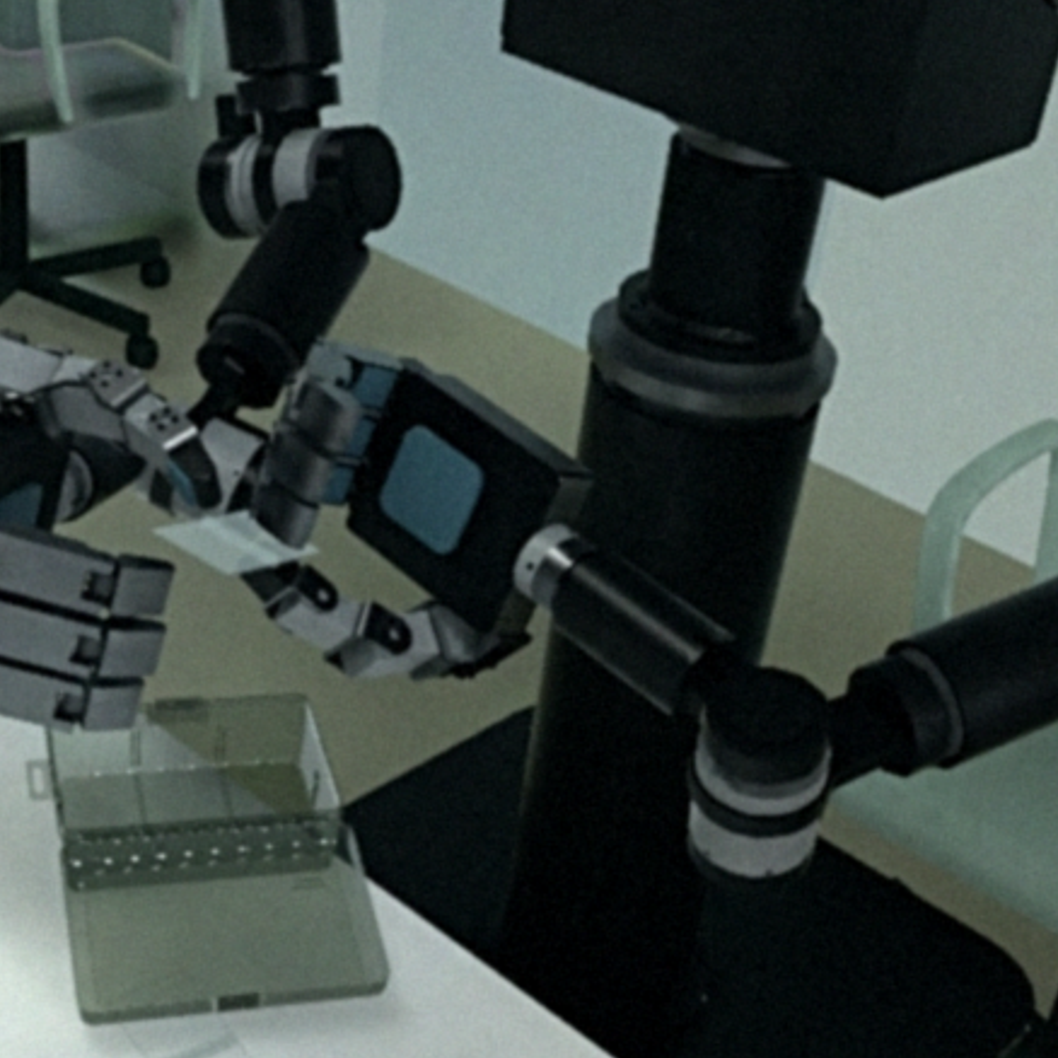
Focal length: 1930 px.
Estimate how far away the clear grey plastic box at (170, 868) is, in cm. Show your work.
Real span ~ 16.5 cm
Edge pixels: (63, 893), (350, 828)
Apparent span = sqrt((350 - 63)**2 + (893 - 828)**2) = 294 px
Depth = focal length * real span / apparent span = 1930 * 16.5 / 294 = 108.3 cm
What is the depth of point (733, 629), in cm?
132.1
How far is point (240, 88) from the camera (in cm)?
136.0
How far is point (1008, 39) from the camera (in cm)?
107.6
